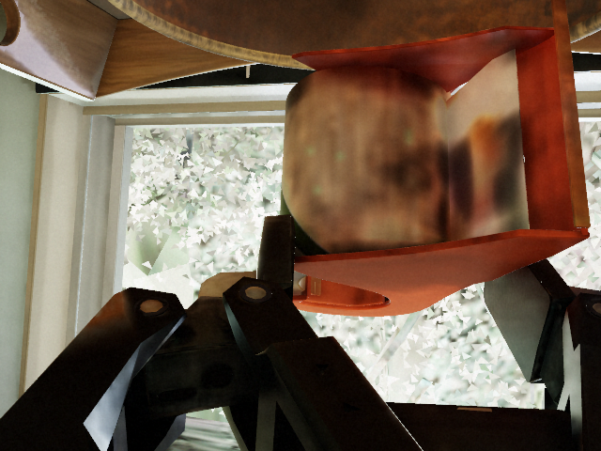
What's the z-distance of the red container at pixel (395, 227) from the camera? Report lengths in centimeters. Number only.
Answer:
15.8
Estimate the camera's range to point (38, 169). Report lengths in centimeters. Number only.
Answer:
69.8
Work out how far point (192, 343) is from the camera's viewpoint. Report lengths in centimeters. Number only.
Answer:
11.6
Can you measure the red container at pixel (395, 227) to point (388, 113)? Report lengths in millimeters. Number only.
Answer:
31
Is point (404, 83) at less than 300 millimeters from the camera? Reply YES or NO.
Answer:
YES
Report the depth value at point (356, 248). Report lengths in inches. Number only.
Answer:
6.2
